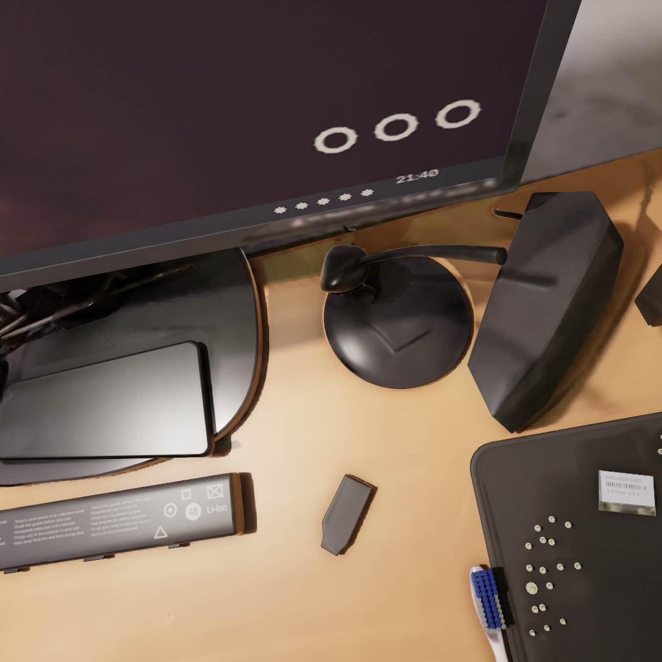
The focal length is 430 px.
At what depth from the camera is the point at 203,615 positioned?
0.891 ft

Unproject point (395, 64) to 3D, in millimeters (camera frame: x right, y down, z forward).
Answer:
(25, -102, 163)

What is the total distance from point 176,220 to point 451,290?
18.8cm

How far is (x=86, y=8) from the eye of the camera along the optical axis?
0.443 feet

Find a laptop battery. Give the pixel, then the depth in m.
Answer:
(180, 512), 0.271 m

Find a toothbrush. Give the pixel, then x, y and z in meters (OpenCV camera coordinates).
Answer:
(484, 583), at (0.088, 0.144, 0.243)

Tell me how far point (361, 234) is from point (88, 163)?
200 mm

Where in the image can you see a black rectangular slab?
[68, 407]

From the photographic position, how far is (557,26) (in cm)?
15.7

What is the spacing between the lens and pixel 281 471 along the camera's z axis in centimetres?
29.2

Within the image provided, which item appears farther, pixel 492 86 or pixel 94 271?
pixel 94 271

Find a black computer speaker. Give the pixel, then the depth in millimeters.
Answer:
(539, 341), 225 millimeters

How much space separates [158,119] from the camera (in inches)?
6.77

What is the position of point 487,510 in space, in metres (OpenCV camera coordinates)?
(0.098, 0.112, 0.266)

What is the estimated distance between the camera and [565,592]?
0.25m

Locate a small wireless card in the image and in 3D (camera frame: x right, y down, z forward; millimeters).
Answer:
(621, 487), at (174, 94, 255)

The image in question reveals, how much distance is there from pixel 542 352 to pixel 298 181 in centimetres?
15.3

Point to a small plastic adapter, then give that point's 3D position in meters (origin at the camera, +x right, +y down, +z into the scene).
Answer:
(335, 520), at (0.003, 0.121, 0.272)

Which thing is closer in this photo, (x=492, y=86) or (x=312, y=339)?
(x=492, y=86)

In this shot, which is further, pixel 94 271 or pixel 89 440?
pixel 89 440

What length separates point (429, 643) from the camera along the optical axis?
9.94 inches

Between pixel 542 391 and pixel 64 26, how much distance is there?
0.902ft

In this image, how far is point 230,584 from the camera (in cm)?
27.5
